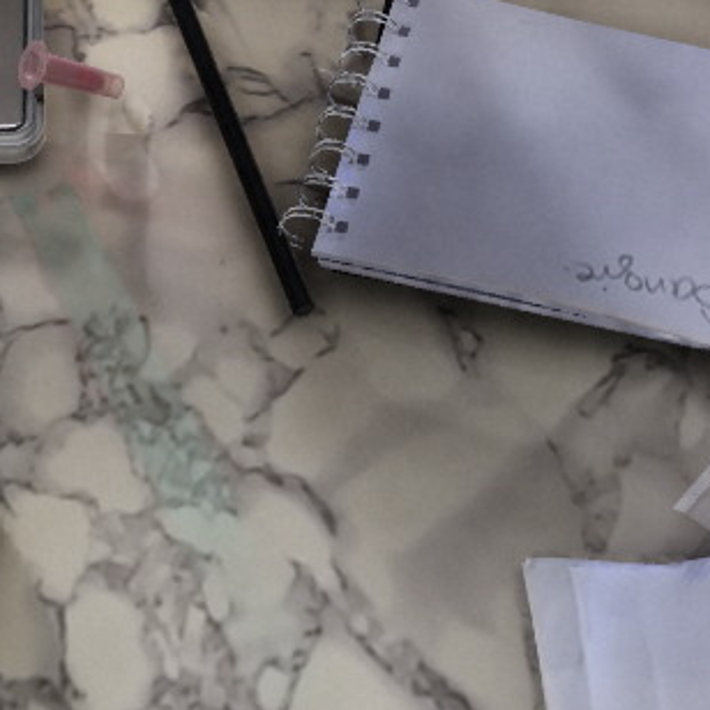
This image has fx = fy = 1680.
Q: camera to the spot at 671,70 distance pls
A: That's 53.4 cm.
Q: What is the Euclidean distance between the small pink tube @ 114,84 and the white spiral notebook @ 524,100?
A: It comes to 12.8 cm.
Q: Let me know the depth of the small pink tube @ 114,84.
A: It's about 52.1 cm away.
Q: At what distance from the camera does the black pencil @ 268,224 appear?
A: Roughly 50.4 cm.
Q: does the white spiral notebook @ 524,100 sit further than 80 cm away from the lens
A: Nope.
